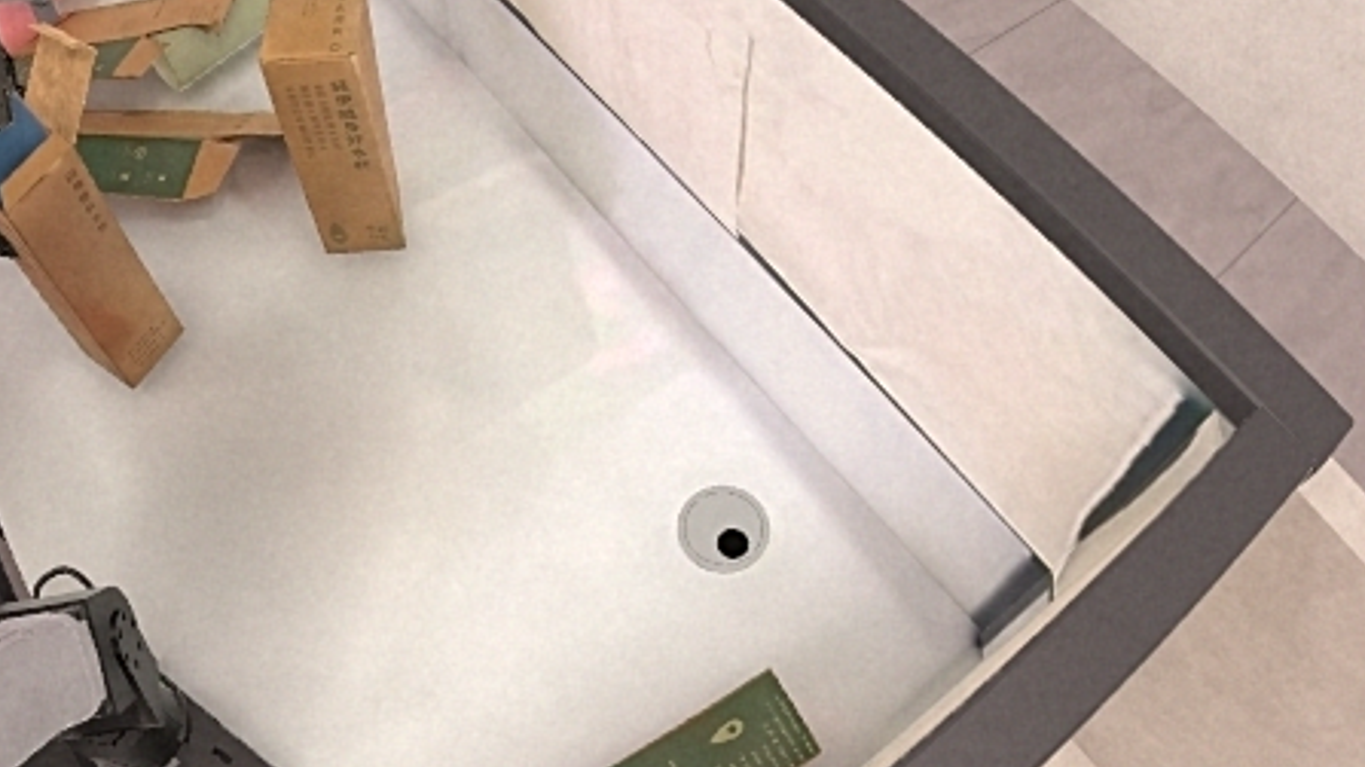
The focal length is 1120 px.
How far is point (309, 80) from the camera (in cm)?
65.3
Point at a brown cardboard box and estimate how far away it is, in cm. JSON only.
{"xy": [120, 300], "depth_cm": 69.0}
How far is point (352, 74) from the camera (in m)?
0.653
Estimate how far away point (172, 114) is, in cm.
86.8
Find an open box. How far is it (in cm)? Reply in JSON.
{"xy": [688, 756], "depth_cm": 56.7}
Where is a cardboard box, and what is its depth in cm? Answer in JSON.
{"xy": [108, 29], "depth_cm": 86.3}
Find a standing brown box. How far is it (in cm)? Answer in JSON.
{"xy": [306, 53], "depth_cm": 63.9}
